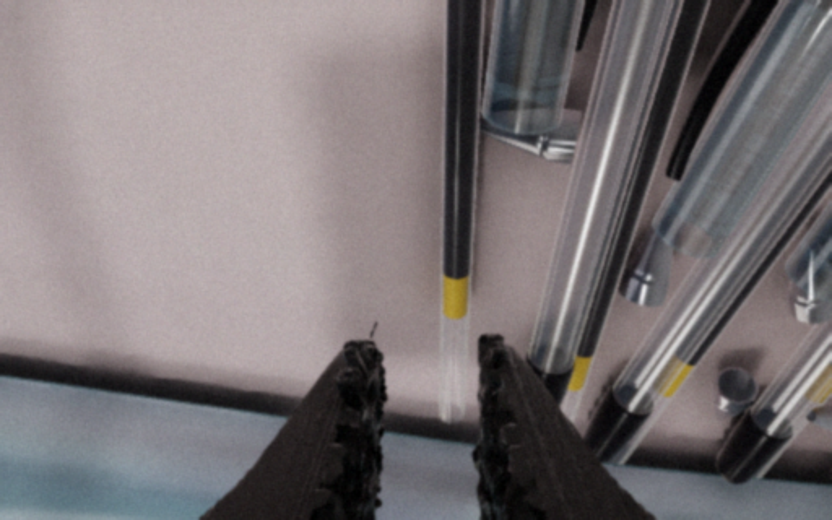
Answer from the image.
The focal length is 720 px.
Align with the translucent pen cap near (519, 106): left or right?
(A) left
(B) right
(B) right
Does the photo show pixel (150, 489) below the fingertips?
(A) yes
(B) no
(A) yes
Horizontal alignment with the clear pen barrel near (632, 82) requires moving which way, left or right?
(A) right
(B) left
(A) right
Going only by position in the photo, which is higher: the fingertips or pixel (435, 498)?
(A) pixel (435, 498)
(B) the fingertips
(B) the fingertips
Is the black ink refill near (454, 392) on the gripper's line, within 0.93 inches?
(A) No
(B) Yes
(A) No
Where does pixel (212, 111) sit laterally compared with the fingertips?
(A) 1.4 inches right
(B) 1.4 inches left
(B) 1.4 inches left
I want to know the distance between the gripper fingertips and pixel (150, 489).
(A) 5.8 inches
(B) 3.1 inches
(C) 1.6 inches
(B) 3.1 inches
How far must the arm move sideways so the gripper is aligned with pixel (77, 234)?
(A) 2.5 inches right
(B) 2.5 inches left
(B) 2.5 inches left
